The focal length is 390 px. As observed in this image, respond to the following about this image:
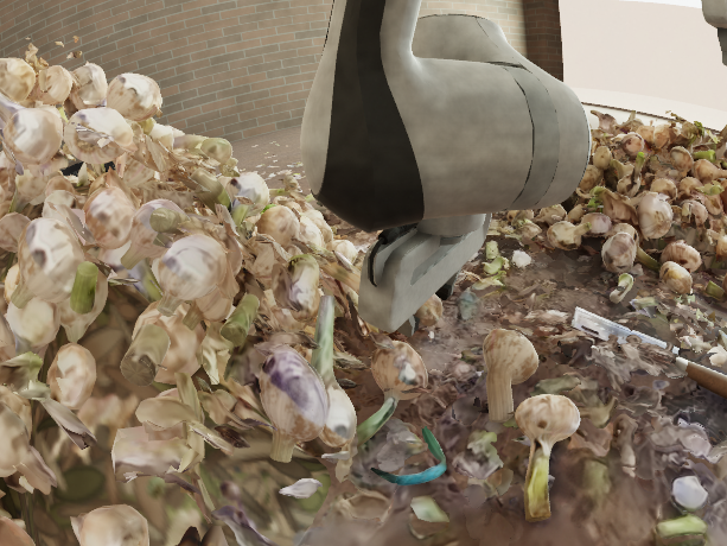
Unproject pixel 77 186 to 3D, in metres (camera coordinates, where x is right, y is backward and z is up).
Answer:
(-0.351, -0.379, 0.111)

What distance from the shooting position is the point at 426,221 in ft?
1.033

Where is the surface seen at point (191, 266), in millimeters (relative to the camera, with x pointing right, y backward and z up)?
(-91, -190, 4)

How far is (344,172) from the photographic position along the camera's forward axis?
17.4 centimetres

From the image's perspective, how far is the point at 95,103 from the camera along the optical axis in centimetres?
28.1

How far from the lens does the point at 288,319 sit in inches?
14.77

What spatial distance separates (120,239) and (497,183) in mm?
228

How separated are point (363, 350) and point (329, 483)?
16.7 centimetres

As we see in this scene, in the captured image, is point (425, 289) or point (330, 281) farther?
point (330, 281)

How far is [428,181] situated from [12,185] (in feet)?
1.526

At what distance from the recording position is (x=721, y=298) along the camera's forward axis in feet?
1.177

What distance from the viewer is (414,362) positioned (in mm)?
326

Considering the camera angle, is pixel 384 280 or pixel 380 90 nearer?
pixel 380 90

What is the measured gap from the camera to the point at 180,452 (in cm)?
17.4

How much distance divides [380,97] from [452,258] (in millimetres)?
240

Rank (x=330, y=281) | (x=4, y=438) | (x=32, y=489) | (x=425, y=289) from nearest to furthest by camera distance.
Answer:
(x=4, y=438), (x=32, y=489), (x=425, y=289), (x=330, y=281)

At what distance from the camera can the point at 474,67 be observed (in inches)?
7.23

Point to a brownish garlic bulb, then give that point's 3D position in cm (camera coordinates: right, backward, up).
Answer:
[507,368], at (12.0, -30.0, -7.9)
